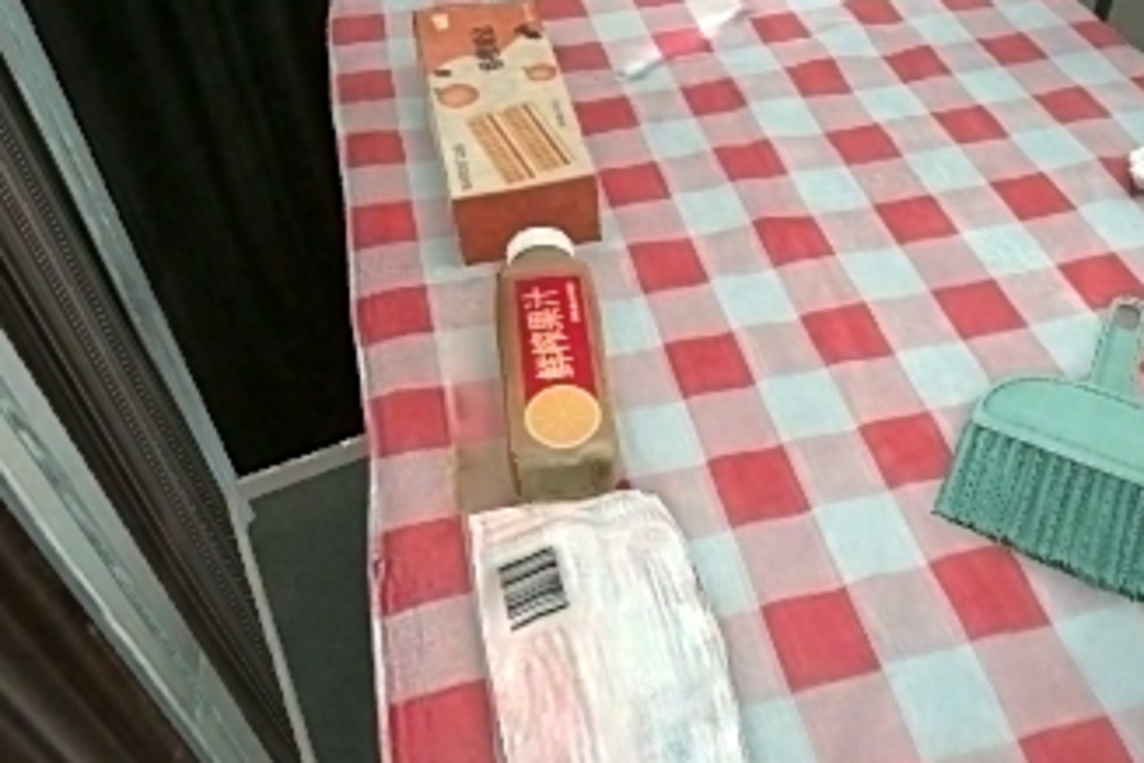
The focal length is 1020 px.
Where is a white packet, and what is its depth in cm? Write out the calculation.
Location: (589, 708)
Opposite edges: (504, 735), (734, 692)
Span in pixels = sqrt((734 - 504)^2 + (735 - 692)^2) = 234 px
Real span ≈ 9.2 cm
Depth = focal length * real span / span in pixels = 1020 * 9.2 / 234 = 40.1 cm
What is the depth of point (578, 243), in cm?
62.5
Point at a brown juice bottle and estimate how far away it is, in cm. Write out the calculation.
Location: (537, 404)
Opposite edges: (500, 379), (607, 369)
Span in pixels = sqrt((607 - 500)^2 + (379 - 369)^2) = 107 px
Real span ≈ 5.2 cm
Depth = focal length * real span / span in pixels = 1020 * 5.2 / 107 = 49.6 cm
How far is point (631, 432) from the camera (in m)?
0.522
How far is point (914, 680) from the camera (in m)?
0.422
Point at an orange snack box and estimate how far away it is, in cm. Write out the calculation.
Location: (519, 85)
Opposite edges: (433, 143), (573, 110)
Span in pixels = sqrt((573 - 433)^2 + (143 - 110)^2) = 144 px
Real span ≈ 8.9 cm
Depth = focal length * real span / span in pixels = 1020 * 8.9 / 144 = 63.0 cm
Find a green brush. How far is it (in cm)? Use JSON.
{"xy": [1082, 449], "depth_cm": 50.0}
